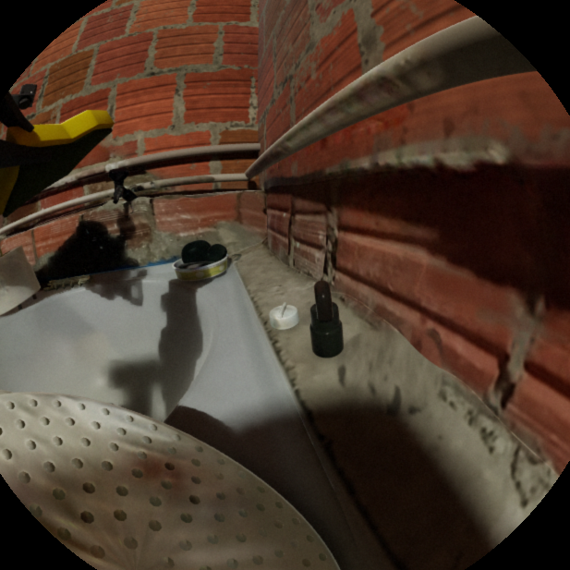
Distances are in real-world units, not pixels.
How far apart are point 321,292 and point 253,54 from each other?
29.01 inches

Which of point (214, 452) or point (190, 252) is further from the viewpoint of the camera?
point (190, 252)

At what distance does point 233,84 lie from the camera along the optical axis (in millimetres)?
454

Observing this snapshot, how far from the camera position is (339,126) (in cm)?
12.6

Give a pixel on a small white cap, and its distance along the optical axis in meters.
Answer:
(279,319), 0.196 meters

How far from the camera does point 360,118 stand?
108 millimetres

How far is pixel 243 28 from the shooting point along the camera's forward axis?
37.9 centimetres

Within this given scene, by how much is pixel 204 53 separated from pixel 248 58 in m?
0.130

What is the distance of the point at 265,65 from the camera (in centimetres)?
37.8

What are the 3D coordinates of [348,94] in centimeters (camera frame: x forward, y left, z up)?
(9.4, -3.5, 10.4)

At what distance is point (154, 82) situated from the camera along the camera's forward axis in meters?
0.385

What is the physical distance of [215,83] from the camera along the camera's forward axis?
1.442 feet

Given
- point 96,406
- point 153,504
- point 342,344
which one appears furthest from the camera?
point 342,344

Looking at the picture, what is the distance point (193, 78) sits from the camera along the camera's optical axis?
0.415 meters

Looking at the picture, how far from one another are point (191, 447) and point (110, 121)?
240 millimetres

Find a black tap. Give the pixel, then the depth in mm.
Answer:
[118,187], 368 mm

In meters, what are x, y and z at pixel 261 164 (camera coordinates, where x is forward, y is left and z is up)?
(0.320, 0.035, 0.183)

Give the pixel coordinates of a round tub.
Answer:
[220, 268]

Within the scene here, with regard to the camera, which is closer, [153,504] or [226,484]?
[153,504]

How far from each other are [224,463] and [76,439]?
0.058 metres

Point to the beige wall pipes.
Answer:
(366,95)
